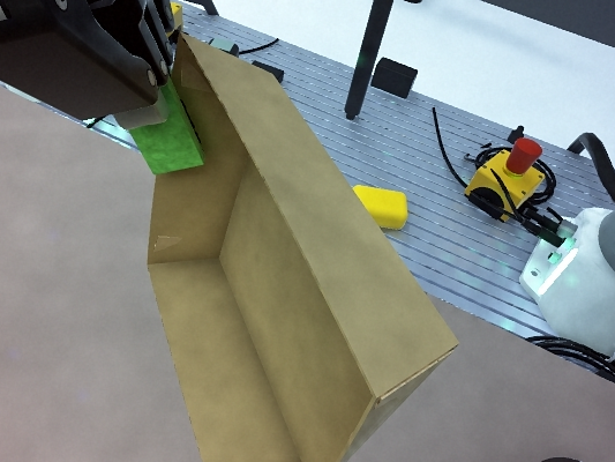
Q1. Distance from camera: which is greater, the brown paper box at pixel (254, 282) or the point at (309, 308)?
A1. the brown paper box at pixel (254, 282)

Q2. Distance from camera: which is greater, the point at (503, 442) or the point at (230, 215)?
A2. the point at (503, 442)

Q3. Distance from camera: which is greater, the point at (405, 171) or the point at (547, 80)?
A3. the point at (547, 80)

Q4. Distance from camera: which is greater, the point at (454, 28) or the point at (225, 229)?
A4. the point at (454, 28)

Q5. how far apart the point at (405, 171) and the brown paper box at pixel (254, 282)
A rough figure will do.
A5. 54 cm

